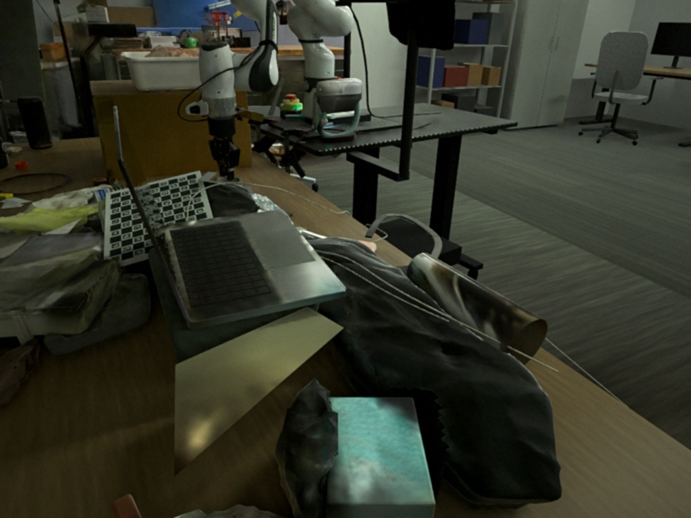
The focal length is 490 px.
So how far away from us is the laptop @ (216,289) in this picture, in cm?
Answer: 71 cm.
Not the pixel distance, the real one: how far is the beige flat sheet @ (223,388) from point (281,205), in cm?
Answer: 86 cm.
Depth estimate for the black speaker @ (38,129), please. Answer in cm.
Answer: 183 cm.
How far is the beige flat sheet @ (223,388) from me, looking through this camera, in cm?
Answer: 57 cm.
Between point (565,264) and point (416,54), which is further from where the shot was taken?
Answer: Point (565,264).
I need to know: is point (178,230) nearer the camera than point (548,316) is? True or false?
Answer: True.
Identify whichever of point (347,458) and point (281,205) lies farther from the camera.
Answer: Point (281,205).
